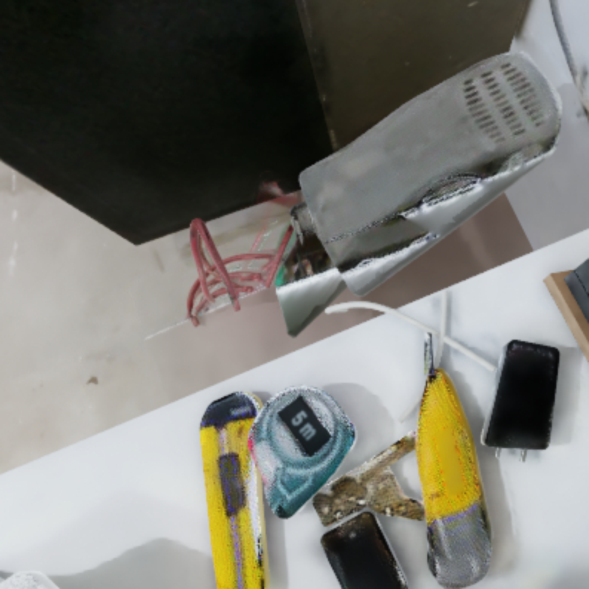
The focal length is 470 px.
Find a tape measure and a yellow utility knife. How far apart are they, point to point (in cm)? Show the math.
Tape measure: pixel (307, 450), depth ≈ 27.2 cm
Yellow utility knife: pixel (242, 558), depth ≈ 27.9 cm
Offset in the image plane ≈ 7.7 cm
Depth offset = 27.9 - 27.2 = 0.7 cm
Total distance = √(offset in the image plane² + depth offset²) = √(7.7² + 0.7²) = 7.7 cm
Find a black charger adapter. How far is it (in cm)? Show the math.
Location: (525, 385)
Opposite edges: (513, 448), (534, 342)
Apparent size = √((534 - 513)² + (448 - 342)²) = 108 px
Physical size ≈ 6.1 cm
Depth = focal length × physical size / apparent size = 470 × 6.1 / 108 = 26.5 cm
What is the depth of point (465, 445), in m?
0.270
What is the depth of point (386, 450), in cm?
28.7
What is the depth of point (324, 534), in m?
0.277
